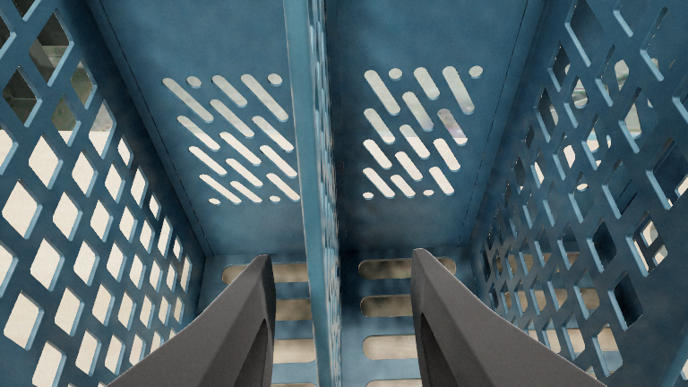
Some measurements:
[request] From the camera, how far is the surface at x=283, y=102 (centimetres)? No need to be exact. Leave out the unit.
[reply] 21
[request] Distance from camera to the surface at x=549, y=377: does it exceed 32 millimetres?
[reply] Yep.
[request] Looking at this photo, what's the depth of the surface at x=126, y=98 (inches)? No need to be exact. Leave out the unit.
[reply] 8
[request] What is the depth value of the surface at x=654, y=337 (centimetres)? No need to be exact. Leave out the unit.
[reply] 12
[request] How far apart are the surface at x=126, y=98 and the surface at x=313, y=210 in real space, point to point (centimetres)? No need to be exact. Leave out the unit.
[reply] 14
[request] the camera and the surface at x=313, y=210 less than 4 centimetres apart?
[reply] Nope.
